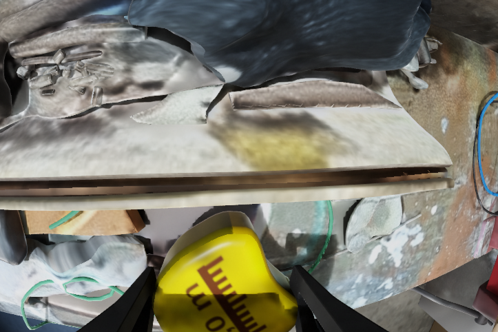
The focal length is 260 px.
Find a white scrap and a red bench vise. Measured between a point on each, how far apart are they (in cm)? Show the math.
White scrap: pixel (170, 107), depth ≈ 12.3 cm
Red bench vise: pixel (490, 231), depth ≈ 17.8 cm
Difference in the image plane ≈ 39.2 cm
Depth difference = 17.8 - 12.3 = 5.5 cm
Total distance = sqrt(difference in the image plane^2 + depth difference^2) = sqrt(39.2^2 + 5.5^2) = 39.6 cm
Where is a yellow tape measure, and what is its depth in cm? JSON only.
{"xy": [244, 293], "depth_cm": 10.5}
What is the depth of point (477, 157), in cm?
17.4
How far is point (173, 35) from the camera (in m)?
0.119
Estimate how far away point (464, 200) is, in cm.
17.8
